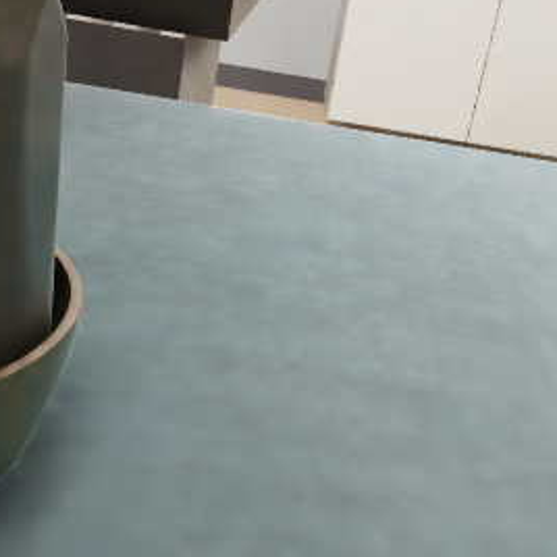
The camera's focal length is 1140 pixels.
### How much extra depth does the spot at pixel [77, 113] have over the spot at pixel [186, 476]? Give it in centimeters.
16.5 cm more distance.

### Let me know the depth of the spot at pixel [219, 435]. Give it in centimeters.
Somewhere near 15.1 cm.

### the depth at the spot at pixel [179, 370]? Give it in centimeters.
16.7 cm.

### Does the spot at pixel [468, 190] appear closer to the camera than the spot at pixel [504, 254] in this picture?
no

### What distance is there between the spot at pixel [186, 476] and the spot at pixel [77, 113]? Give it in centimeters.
Around 18.3 cm.

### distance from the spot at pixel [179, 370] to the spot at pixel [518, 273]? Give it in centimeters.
Looks like 9.7 cm.

